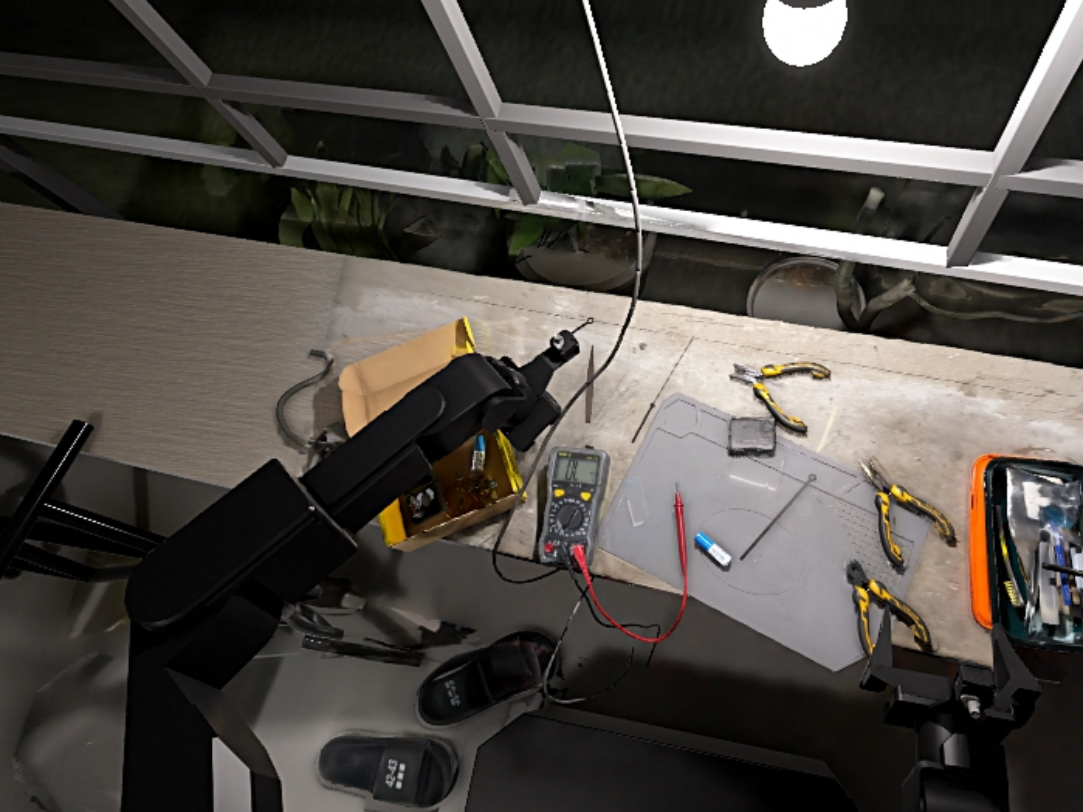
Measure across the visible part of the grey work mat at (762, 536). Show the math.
Physical span ≈ 23.0 cm
Edge pixels: (724, 613), (808, 448)
Apparent span = √((808 − 724)² + (613 − 448)²) = 185 px
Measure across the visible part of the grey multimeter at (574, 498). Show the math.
Physical span ≈ 13.3 cm
Edge pixels: (568, 554), (581, 447)
Apparent span = √((581 − 568)² + (554 − 447)²) = 108 px
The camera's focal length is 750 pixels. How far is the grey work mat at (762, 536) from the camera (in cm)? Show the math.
Distance = focal length × physical span ÷ apparent span = 750 × 23.0 ÷ 185 = 93.2 cm
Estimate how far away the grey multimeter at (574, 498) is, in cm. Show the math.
Distance = focal length × physical span ÷ apparent span = 750 × 13.3 ÷ 108 = 92.4 cm
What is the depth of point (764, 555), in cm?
91.5
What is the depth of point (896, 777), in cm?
127.7
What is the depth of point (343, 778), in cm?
140.7
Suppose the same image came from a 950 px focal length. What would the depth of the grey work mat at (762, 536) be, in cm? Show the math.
Distance = focal length × physical span ÷ apparent span = 950 × 23.0 ÷ 185 = 118.1 cm
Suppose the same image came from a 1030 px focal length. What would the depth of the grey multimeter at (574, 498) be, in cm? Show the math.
Distance = focal length × physical span ÷ apparent span = 1030 × 13.3 ÷ 108 = 126.8 cm
